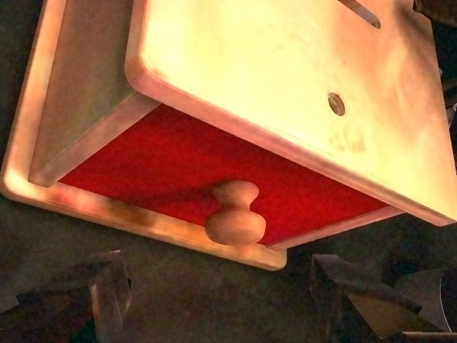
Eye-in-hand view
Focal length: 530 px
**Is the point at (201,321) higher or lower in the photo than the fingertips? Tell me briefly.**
The point at (201,321) is lower in the photo.

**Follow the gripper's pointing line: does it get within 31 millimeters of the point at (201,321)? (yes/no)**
No.

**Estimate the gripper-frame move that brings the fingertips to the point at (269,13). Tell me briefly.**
Shift 15 millimeters right, 74 millimeters up and 33 millimeters forward.

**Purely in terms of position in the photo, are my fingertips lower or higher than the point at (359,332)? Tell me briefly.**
In the photo, the fingertips appear higher than the point at (359,332).

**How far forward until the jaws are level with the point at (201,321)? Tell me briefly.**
74 millimeters ahead.

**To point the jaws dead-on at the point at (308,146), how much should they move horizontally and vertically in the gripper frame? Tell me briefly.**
Go 26 millimeters right and 36 millimeters up.

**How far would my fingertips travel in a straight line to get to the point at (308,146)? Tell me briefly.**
That's about 46 millimeters.

